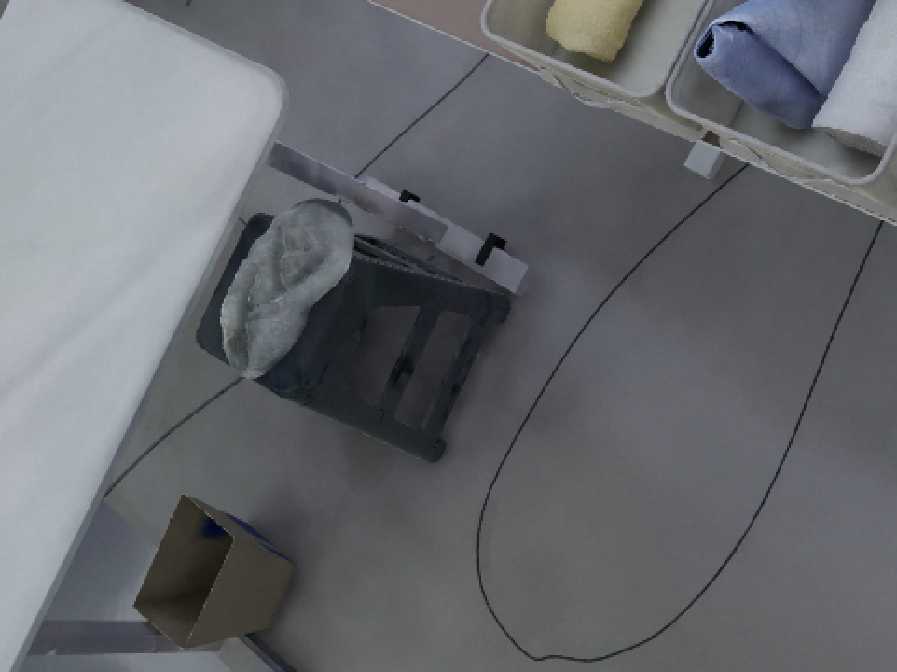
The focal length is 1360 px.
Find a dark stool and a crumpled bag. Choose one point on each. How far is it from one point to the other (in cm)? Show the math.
Dark stool: pixel (383, 286), depth ≈ 219.9 cm
Crumpled bag: pixel (275, 292), depth ≈ 217.6 cm
Gap across the image ≈ 17.3 cm
Depth gap = 219.9 - 217.6 = 2.3 cm
Total distance = sqrt(gap across the image^2 + depth gap^2) = sqrt(17.3^2 + 2.3^2) = 17.5 cm
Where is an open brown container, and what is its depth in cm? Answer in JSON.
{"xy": [220, 579], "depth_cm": 233.7}
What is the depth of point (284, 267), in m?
2.16
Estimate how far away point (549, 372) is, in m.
2.39
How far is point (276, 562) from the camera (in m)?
2.49
